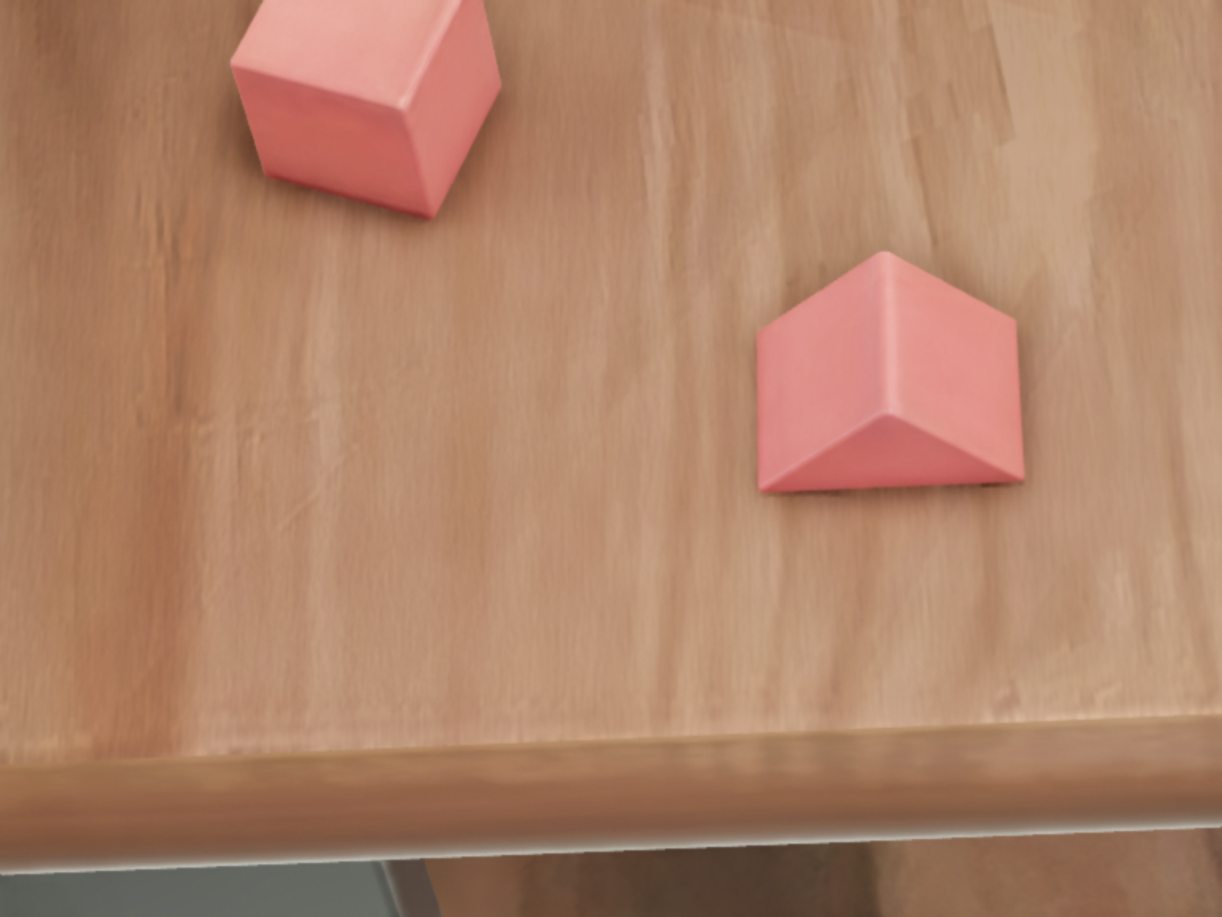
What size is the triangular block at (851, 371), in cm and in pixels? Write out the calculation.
Physical size ≈ 3.9 cm
Edges: (757, 375), (1018, 364)
Size in the image = √((1018 - 757)² + (375 - 364)²) = 261 px
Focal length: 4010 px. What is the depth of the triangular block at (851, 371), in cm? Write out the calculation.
Depth = focal length × physical size / size in the image = 4010 × 3.9 / 261 = 59.9 cm
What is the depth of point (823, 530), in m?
0.588
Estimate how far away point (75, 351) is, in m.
0.620
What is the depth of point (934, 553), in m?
0.584
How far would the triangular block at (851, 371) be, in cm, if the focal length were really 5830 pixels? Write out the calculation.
Depth = focal length × physical size / size in the image = 5830 × 3.9 / 261 = 87.1 cm
